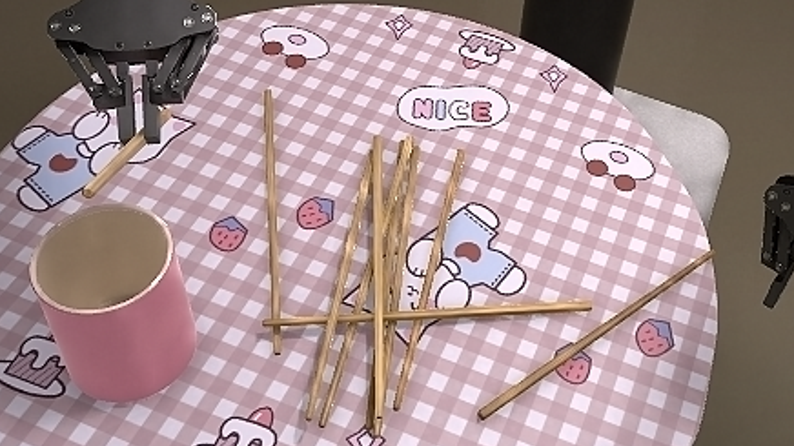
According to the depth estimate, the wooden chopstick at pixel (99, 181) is 0.442 metres from the camera.
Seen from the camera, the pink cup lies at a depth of 0.630 metres.
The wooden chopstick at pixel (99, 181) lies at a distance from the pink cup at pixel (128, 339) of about 0.231 metres.
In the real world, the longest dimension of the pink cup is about 0.133 metres.
